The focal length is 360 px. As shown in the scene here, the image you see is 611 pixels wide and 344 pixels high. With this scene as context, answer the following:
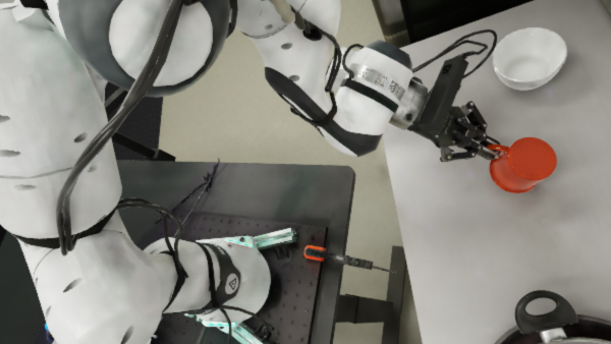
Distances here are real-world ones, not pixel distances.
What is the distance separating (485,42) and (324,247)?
0.623 metres

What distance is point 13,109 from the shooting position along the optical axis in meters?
0.257

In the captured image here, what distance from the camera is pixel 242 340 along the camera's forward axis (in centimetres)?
70.5

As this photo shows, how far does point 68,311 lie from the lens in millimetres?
365

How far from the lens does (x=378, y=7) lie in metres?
0.929

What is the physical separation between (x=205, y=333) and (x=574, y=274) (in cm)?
68.0

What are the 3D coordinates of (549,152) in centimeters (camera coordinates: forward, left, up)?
(62.9, -42.4, 3.5)

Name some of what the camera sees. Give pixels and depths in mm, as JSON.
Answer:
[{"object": "white bowl", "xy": [522, 68], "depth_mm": 802}, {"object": "red mug", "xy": [523, 170], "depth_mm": 628}, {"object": "black cooking pot", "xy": [549, 322], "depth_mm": 547}]

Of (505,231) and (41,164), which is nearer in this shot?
(41,164)

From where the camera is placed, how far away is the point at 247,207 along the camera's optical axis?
2.788 ft

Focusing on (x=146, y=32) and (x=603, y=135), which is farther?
(x=603, y=135)

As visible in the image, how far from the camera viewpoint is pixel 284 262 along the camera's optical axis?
751 millimetres

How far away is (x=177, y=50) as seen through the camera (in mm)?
239

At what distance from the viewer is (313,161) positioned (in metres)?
2.041

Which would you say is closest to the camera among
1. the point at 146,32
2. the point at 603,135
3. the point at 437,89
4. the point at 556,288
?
the point at 146,32

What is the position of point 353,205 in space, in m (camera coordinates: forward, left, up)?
(1.849, -0.247, -0.168)

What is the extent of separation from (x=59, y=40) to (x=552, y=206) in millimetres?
799

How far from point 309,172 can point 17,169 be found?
57.7 centimetres
